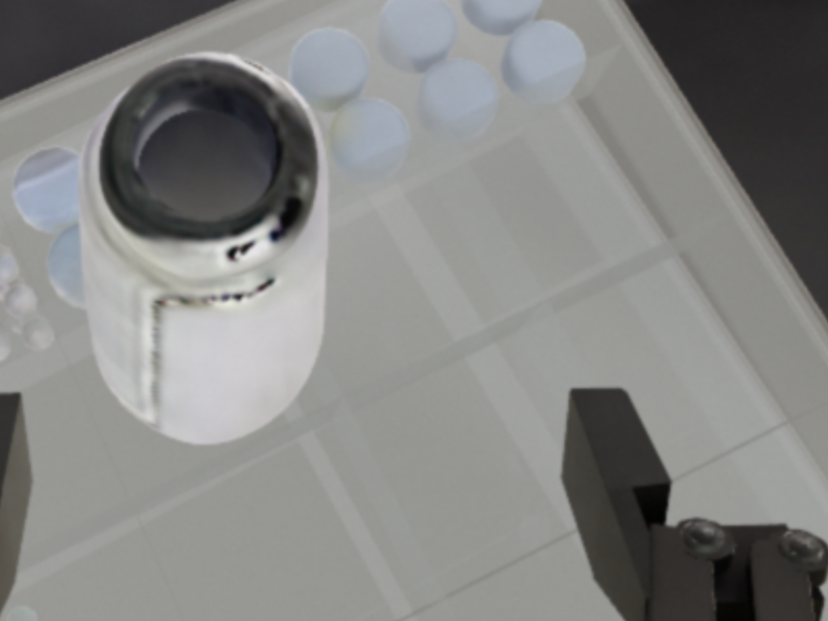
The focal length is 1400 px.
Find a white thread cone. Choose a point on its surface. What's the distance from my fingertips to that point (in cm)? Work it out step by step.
Where the fingertips would meet: at (296, 441), depth ≈ 18.6 cm
White thread cone: at (210, 318), depth ≈ 23.1 cm
Ahead = object depth − fingertip depth = 23.1 − 18.6 = 4.5 cm
Right of the fingertips ≈ -1.2 cm
Down from the fingertips ≈ -1.2 cm
Distance = √(ahead² + right² + down²) = √(4.5² + (-1.2)² + (-1.2)²) = 4.8 cm
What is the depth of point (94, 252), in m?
0.23
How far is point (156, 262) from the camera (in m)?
0.22
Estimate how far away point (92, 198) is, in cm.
22.7
